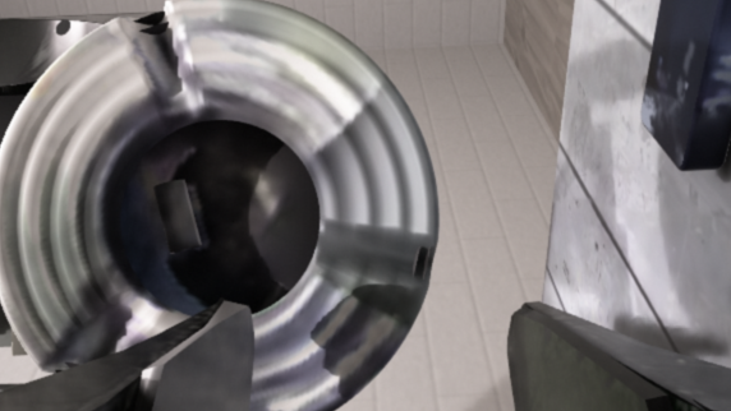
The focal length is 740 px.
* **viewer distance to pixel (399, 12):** 1971 mm.
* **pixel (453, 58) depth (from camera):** 1948 mm.
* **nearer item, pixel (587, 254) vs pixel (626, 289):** Pixel (626, 289).
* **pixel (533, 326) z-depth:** 109 mm.
